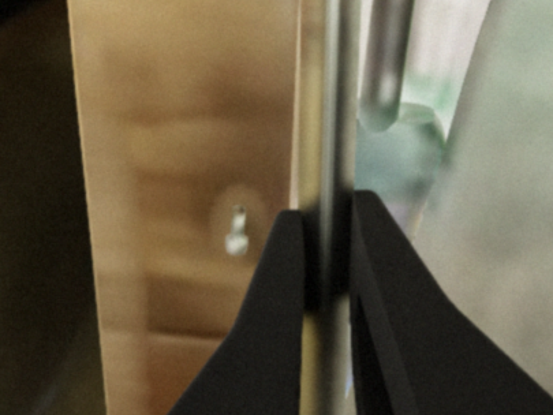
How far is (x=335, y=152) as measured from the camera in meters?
0.138

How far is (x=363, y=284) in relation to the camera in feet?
0.423

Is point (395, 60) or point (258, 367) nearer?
point (258, 367)

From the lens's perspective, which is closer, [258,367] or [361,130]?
[258,367]

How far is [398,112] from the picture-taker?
19.2cm

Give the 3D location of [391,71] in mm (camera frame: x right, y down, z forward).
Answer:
(21, -25, 185)

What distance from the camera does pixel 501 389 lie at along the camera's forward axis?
97mm

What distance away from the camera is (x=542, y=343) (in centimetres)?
18.1

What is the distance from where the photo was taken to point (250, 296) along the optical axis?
12.1 centimetres

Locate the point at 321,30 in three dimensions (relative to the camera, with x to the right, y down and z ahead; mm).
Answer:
(6, -23, 131)

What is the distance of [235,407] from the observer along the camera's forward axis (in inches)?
3.93

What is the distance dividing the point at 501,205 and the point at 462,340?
0.072 m

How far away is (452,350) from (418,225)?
84 mm

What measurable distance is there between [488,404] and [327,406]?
0.065 meters

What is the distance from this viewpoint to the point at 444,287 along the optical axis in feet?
0.604

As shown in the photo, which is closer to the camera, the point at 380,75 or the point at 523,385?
the point at 523,385

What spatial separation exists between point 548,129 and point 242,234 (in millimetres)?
82

